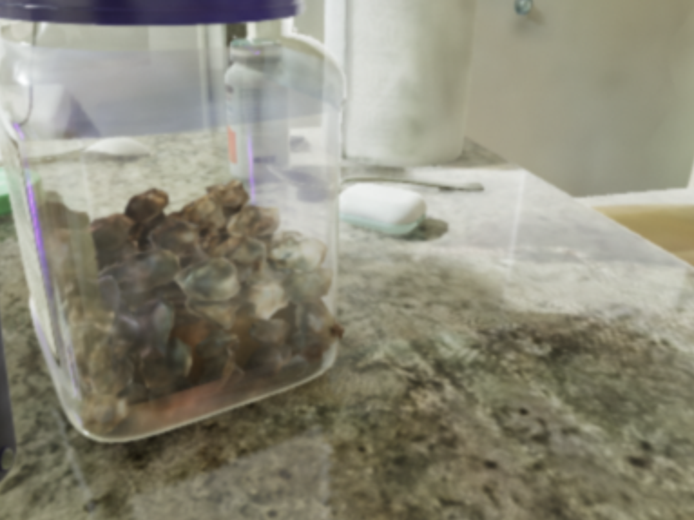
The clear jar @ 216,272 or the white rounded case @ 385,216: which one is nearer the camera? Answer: the clear jar
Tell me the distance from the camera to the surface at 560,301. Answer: about 36 centimetres
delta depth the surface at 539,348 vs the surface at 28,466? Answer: about 8 centimetres
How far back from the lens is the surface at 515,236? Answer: about 43 centimetres
